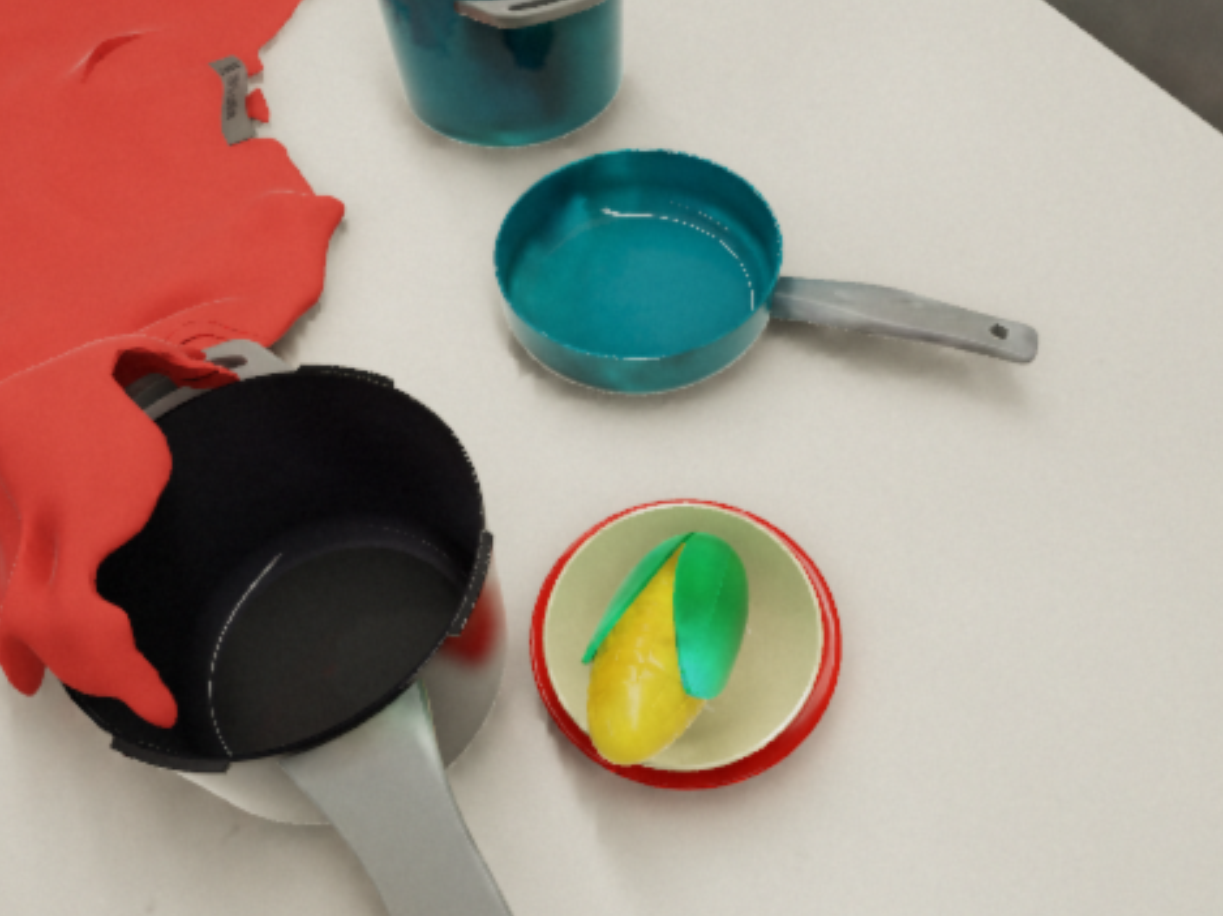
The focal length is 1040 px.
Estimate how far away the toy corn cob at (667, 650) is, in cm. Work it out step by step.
Actual span ≈ 3.8 cm
Edge pixels: (602, 618), (727, 680)
Span in pixels = √((727 - 602)² + (680 - 618)²) = 140 px
Depth = focal length · actual span / span in pixels = 1040 · 3.8 / 140 = 28.2 cm
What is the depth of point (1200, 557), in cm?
35.7
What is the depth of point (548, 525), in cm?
37.0
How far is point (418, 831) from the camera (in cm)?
24.1
